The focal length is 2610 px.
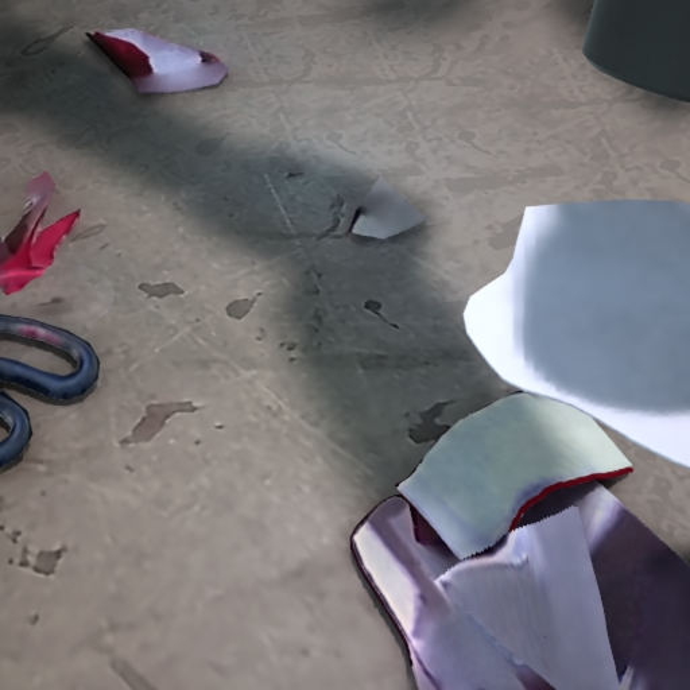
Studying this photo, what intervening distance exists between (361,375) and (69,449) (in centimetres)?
14.1

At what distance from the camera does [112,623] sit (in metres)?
1.140

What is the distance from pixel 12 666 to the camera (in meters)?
1.128

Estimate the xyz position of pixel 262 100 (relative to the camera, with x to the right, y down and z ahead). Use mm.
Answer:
(-43, -128, 1359)

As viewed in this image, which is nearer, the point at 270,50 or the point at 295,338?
the point at 295,338

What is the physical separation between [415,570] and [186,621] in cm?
10.3

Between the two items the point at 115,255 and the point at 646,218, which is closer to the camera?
the point at 646,218

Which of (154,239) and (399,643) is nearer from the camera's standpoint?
(399,643)

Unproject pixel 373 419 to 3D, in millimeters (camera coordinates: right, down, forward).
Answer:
(13, 35, 1209)

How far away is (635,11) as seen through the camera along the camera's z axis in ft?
2.836

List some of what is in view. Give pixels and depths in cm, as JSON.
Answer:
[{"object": "dark handled scissors", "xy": [47, 333], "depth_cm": 124.5}, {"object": "lilac red scrap", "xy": [167, 69], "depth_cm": 137.4}]

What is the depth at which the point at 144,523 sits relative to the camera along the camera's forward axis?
1176 millimetres

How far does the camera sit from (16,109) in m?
1.366

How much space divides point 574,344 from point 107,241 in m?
0.398

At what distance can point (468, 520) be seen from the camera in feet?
3.682

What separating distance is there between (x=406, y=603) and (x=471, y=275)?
0.666 ft

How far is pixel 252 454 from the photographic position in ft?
3.934

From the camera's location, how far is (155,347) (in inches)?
49.11
